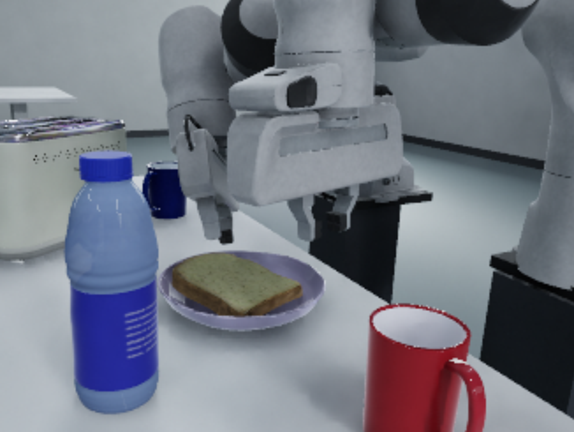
What's the spatial distance between the red mug @ (418, 388) and the purple plate @ (309, 279)? Answer: 30.0 cm
Who is nearer to the camera, the toaster @ (32, 164) or the blue drink bottle @ (103, 261)? Answer: The blue drink bottle
Now determine: the red mug @ (418, 388) or the purple plate @ (309, 279), which is farther from the camera? Answer: The purple plate
checking depth order, the point at (64, 228) or the point at (405, 401) nearer the camera? Answer: The point at (405, 401)
